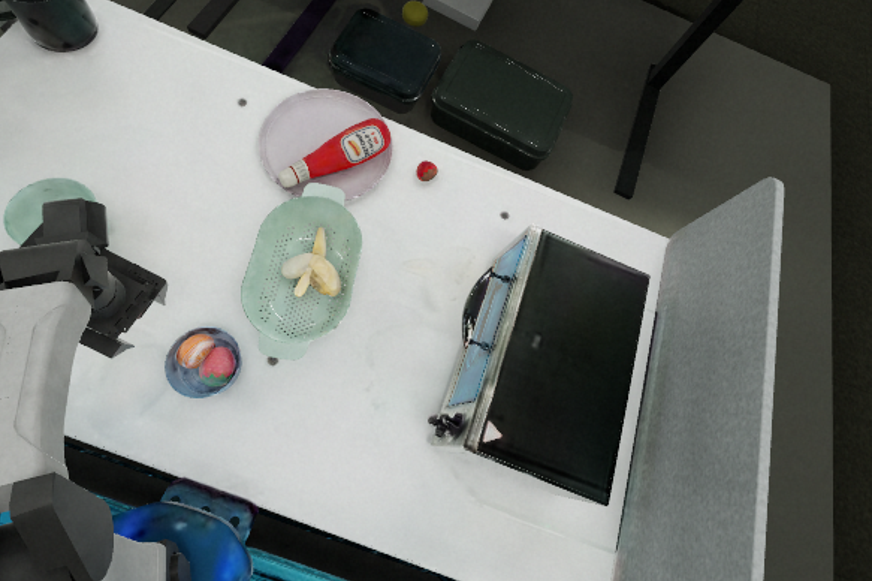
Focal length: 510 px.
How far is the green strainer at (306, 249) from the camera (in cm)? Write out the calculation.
Actual size ≈ 31.1 cm
Endpoints: (279, 359), (323, 184)
Size in pixels = sqrt((323 - 279)^2 + (359 - 184)^2) = 180 px
Distance = focal length * actual size / size in pixels = 510 * 31.1 / 180 = 88.1 cm
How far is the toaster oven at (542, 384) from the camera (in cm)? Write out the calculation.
Actual size ≈ 38.1 cm
Endpoints: (513, 478), (585, 247)
Size in pixels = sqrt((585 - 513)^2 + (478 - 247)^2) = 242 px
Distance = focal length * actual size / size in pixels = 510 * 38.1 / 242 = 80.3 cm
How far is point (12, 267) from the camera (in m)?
0.481
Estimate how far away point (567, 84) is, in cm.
205.1
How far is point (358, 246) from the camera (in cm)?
93.5
